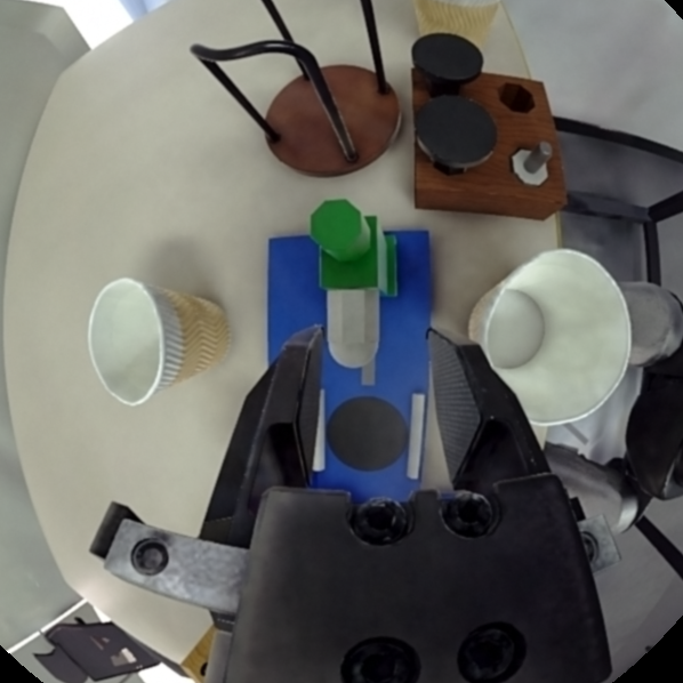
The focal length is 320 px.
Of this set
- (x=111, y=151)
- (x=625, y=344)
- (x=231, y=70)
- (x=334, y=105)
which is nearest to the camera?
(x=625, y=344)

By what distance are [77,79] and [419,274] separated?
64.4 cm

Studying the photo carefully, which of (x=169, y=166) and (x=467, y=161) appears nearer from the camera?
(x=467, y=161)

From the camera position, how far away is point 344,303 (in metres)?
0.128

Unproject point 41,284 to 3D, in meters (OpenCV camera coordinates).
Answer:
(-0.408, -0.068, 0.293)

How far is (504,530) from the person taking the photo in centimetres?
2.6

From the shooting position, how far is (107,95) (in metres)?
0.250

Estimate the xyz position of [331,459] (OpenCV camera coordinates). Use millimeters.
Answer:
(-6, 81, 208)

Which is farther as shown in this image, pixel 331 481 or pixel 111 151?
pixel 111 151

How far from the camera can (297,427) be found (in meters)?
0.060

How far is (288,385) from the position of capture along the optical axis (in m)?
0.066

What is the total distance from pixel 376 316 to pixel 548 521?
0.368 feet

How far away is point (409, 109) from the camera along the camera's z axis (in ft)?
0.613

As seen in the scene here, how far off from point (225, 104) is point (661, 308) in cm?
47.9

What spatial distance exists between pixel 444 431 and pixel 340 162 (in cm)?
18.3

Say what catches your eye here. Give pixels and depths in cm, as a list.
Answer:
- black flat-topped peg [464, 65]: 11.2 cm
- wire holder [361, 105]: 18.4 cm

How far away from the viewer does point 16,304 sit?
31.8 cm

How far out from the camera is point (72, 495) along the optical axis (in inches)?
12.46
